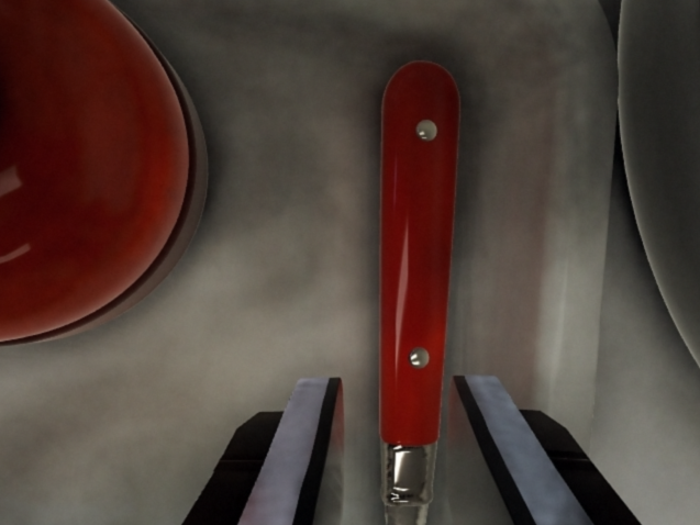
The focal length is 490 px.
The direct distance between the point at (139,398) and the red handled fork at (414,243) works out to seven centimetres.
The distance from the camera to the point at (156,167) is eight centimetres.
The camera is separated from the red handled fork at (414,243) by eleven centimetres.
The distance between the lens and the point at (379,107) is twelve centimetres.
